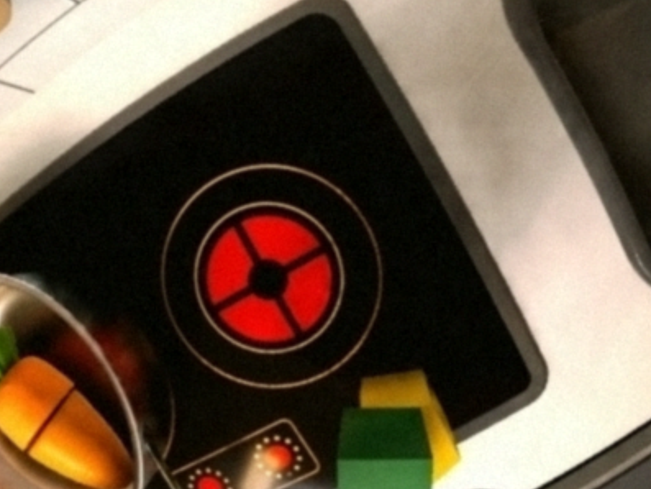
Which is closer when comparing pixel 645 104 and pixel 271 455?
pixel 271 455

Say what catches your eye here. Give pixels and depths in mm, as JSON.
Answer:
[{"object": "orange toy carrot", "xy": [102, 455], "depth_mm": 201}, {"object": "green block", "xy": [387, 453], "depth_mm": 141}]

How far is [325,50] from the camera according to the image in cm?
20.7

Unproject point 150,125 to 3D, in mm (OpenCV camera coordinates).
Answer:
(-73, -50, 215)

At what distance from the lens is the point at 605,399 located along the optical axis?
8.37 inches

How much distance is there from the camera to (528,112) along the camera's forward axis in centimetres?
20.6

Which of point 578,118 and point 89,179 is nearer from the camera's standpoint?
point 578,118

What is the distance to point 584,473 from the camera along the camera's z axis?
35.5 centimetres

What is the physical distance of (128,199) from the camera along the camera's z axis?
0.716ft

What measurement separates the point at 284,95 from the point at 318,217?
0.165ft

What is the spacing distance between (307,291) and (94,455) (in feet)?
0.37

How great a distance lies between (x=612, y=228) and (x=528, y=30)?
90 mm

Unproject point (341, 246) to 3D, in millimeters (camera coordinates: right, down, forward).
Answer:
(6, 1, 213)

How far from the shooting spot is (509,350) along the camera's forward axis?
0.692ft

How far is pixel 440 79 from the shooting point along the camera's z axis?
0.682 feet

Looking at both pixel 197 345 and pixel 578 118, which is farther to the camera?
pixel 197 345

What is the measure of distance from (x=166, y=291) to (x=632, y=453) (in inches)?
13.65

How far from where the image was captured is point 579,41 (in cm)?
25.6
